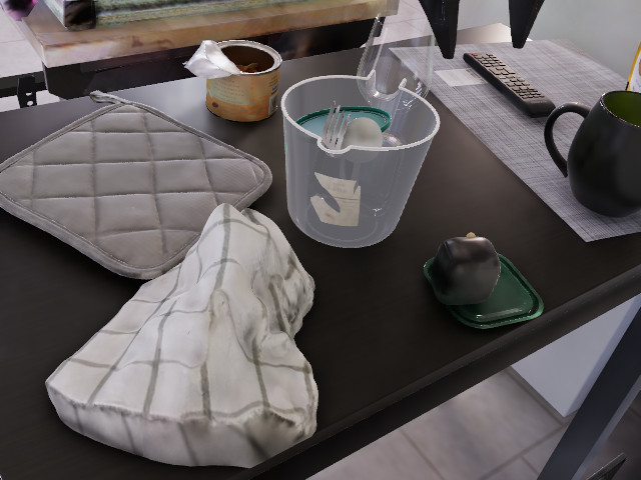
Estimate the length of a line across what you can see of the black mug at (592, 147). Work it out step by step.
True size ~ 10.7 cm
Edges: (592, 107), (592, 211)
Size in the image = 211 - 107 = 104 px
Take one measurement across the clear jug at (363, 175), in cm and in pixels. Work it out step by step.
True size ~ 15.9 cm
Edges: (358, 76), (368, 245)
Size in the image = sqrt((368 - 358)**2 + (245 - 76)**2) = 169 px
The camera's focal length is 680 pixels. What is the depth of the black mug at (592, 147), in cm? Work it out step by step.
Depth = focal length * true size / size in the image = 680 * 10.7 / 104 = 70.0 cm
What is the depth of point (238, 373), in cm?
45.0
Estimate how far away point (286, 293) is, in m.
0.523
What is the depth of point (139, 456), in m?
0.440
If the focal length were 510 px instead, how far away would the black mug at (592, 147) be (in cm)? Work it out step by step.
Depth = focal length * true size / size in the image = 510 * 10.7 / 104 = 52.5 cm
